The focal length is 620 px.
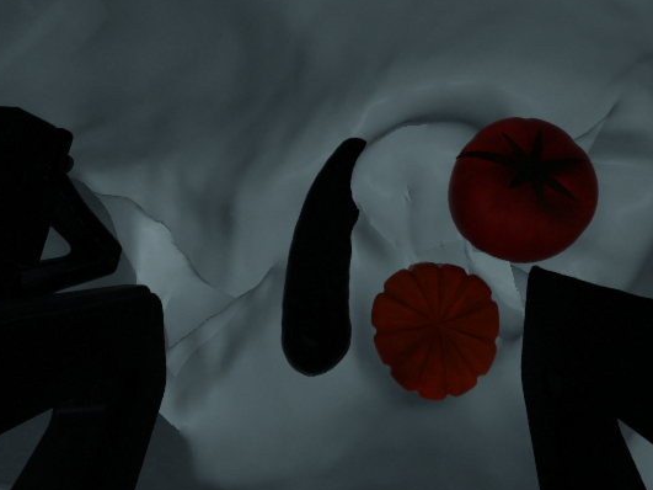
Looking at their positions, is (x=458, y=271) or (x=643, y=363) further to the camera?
(x=458, y=271)

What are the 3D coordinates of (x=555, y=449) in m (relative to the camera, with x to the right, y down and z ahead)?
(0.025, 0.022, 0.067)

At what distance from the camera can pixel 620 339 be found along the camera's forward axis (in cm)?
5.0

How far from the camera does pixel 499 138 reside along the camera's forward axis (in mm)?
308

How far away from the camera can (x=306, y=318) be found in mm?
324

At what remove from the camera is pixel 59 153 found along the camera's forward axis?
0.695ft

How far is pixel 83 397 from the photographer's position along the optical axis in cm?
7.3

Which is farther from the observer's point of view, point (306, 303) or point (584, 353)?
point (306, 303)

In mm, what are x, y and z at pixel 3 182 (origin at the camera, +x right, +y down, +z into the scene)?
(-96, -19, 192)

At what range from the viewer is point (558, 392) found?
0.223 feet

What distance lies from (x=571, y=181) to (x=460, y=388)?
11.6cm

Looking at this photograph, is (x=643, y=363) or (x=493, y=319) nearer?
(x=643, y=363)

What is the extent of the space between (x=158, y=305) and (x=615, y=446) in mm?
58

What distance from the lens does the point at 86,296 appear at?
67 mm

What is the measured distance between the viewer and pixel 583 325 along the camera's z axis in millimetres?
59

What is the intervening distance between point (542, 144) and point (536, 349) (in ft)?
0.820
